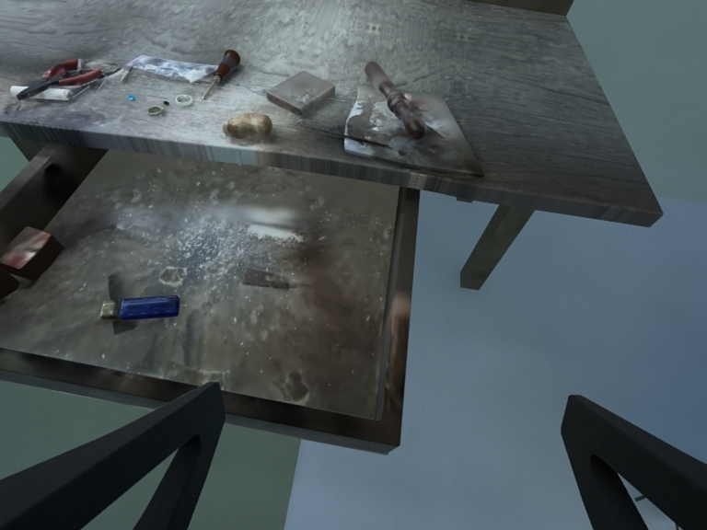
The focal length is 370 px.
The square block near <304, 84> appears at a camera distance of 0.515 metres.
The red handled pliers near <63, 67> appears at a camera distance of 0.492 metres.
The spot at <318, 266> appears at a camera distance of 0.485 metres.
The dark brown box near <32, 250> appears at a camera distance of 0.421 metres.
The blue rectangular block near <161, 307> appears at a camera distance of 0.417 metres.
